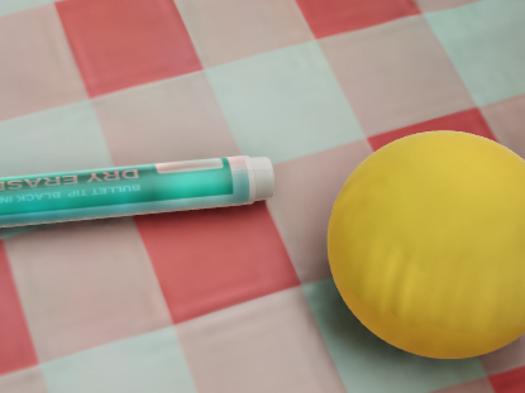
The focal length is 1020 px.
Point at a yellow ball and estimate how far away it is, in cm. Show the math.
Pixel: (442, 287)
Endpoints: (426, 131), (426, 356)
Size in the image = 356 - 131 = 225 px
True size ≈ 5.9 cm
Distance = focal length * true size / size in the image = 1020 * 5.9 / 225 = 26.7 cm
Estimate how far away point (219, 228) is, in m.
0.32
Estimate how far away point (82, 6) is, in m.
0.35
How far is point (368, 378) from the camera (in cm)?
29.4
